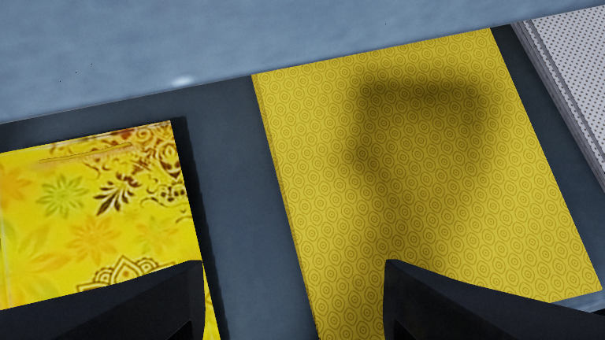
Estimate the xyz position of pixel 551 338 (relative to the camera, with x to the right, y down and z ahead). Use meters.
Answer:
(0.024, 0.016, 0.060)

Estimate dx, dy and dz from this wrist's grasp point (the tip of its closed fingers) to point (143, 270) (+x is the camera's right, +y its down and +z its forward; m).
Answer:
(-0.114, 0.048, 0.322)

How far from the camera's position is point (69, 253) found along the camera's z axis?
45.6cm

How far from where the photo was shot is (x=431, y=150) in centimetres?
49.8

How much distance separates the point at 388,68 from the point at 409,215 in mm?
133

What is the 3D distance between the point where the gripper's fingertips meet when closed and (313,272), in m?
0.33

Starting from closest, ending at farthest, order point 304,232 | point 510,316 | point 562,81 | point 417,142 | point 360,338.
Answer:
point 510,316, point 360,338, point 304,232, point 417,142, point 562,81

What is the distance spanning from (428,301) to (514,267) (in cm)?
39.5

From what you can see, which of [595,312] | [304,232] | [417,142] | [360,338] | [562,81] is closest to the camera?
[360,338]

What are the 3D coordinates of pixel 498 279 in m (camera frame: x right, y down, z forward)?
(0.143, 0.080, 0.454)

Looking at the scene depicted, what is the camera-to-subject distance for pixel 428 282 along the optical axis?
0.10m

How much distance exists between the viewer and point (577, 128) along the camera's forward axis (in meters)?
0.54

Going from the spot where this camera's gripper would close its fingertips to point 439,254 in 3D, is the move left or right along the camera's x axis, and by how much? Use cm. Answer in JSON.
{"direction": "right", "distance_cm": 10.4}

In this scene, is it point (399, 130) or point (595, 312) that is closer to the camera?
point (399, 130)

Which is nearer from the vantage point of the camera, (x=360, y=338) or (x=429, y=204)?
(x=360, y=338)

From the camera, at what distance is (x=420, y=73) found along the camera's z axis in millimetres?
528

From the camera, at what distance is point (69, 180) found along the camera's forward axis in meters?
0.48

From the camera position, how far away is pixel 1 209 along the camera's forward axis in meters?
0.47

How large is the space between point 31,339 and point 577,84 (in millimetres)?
562

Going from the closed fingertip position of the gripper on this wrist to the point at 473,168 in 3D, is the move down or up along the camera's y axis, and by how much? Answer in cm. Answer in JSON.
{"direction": "up", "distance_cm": 2.6}

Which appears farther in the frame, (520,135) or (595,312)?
(595,312)

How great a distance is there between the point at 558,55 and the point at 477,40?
0.08m

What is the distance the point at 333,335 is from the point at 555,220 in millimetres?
190

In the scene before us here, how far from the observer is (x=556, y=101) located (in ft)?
1.85

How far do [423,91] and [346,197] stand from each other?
0.12 metres

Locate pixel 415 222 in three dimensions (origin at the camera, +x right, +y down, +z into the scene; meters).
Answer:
(0.086, 0.040, 0.473)

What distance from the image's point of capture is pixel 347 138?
0.50 m
